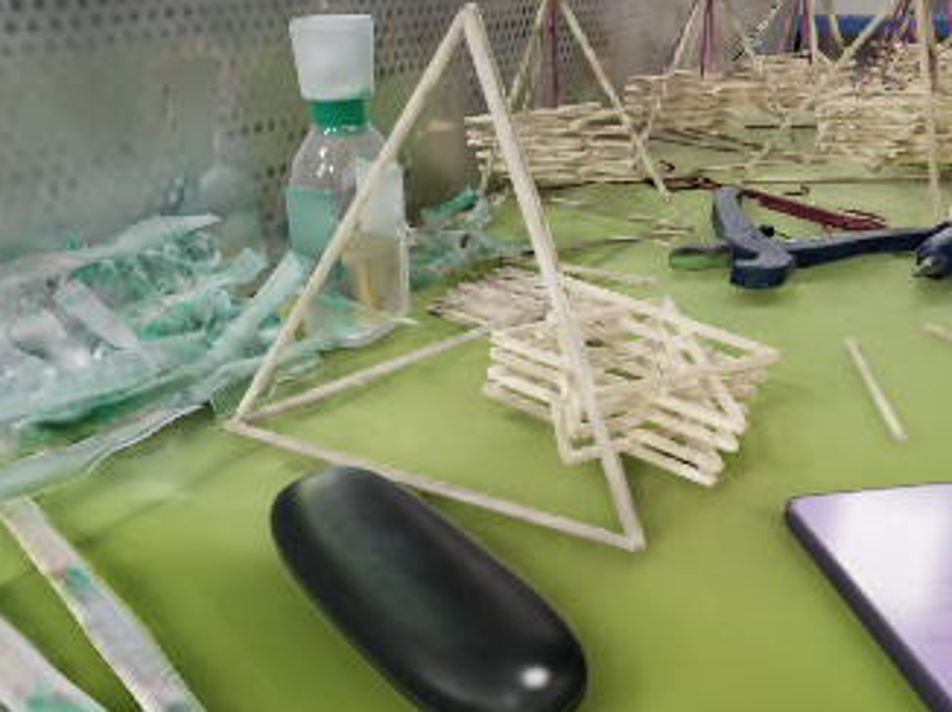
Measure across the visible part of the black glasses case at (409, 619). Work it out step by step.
Real span ≈ 5.0 cm
Edge pixels: (367, 662), (484, 545)
Span in the image = √((484 − 367)² + (662 − 545)²) = 165 px
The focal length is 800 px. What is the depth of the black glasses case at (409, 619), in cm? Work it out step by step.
Distance = focal length × real span / span in the image = 800 × 5.0 / 165 = 24.2 cm
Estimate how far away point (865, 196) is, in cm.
66.4
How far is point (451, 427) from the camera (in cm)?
36.3
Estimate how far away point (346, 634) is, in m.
0.236
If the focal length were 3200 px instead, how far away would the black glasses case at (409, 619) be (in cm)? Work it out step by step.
Distance = focal length × real span / span in the image = 3200 × 5.0 / 165 = 97.0 cm
